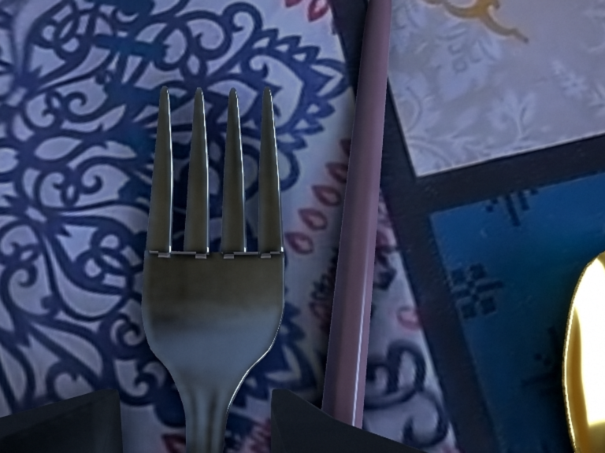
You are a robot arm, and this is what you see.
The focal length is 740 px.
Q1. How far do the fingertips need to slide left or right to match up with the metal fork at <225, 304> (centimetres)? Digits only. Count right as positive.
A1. 0.4

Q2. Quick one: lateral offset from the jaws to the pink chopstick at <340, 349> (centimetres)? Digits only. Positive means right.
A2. 2.4

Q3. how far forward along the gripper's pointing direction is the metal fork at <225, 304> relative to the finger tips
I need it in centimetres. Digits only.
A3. 1.8

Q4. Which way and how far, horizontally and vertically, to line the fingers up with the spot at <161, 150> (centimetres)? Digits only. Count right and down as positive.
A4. (-0.9, -4.0)

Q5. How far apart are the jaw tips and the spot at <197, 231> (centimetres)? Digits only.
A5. 3.6

